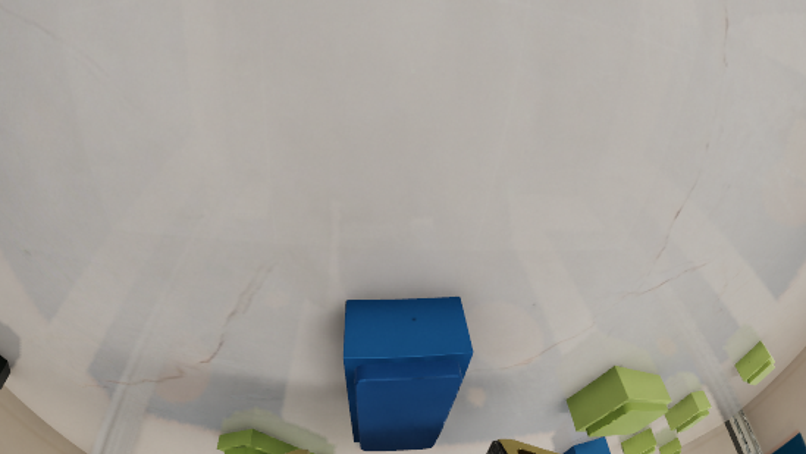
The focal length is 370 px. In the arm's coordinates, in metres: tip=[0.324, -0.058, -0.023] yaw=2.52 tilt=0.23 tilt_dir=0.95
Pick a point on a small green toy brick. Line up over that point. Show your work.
Small green toy brick: pixel (684, 412)
Spot straight below the gripper: (401, 433)
Gap right in the picture ≈ 0.249 m
Gap up in the picture ≈ -0.124 m, ignoring height (the point only appears above the landing spot because of the viewpoint)
Picture right, in the arm's axes = (cos(yaw), sin(yaw)) = (cos(2.52), sin(2.52)) = (-0.813, 0.582)
Picture up, in the arm's axes = (-sin(yaw), cos(yaw)) = (-0.582, -0.813)
Move = gap right · picture right + gap up · picture up = 0.249 · (-0.813, 0.582) + (-0.124) · (-0.582, -0.813) = (-0.130, 0.246) m
New position = tip + move = (0.324, -0.058) + (-0.130, 0.246) = (0.194, 0.188) m
Distance to move = √((-0.130)² + 0.246²) = 0.278 m
Lined up already (within 0.02 m)? 0.278 ≥ 0.02, so no
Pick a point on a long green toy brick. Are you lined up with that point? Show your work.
Long green toy brick: pixel (615, 397)
Spot straight below the gripper: (401, 433)
Gap right in the picture ≈ 0.101 m
Gap up in the picture ≈ -0.022 m, ignoring height (the point only appears above the landing spot because of the viewpoint)
Picture right, in the arm's axes = (cos(yaw), sin(yaw)) = (cos(2.52), sin(2.52)) = (-0.813, 0.582)
Picture up, in the arm's axes = (-sin(yaw), cos(yaw)) = (-0.582, -0.813)
Move = gap right · picture right + gap up · picture up = 0.101 · (-0.813, 0.582) + (-0.022) · (-0.582, -0.813) = (-0.069, 0.077) m
New position = tip + move = (0.324, -0.058) + (-0.069, 0.077) = (0.255, 0.019) m
Distance to move = √((-0.069)² + 0.077²) = 0.103 m
Lined up (within 0.02 m)? 0.103 ≥ 0.02, so no
